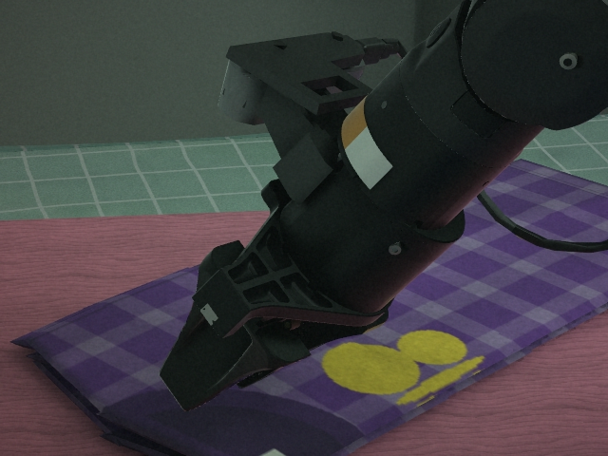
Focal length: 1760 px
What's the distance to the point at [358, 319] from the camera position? 0.699 m
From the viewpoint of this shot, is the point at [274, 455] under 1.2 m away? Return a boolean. true
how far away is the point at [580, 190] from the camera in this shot 1.061 m
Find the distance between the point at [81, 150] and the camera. 1.352 m
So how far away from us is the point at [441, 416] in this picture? 0.830 m
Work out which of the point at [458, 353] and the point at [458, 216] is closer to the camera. the point at [458, 216]
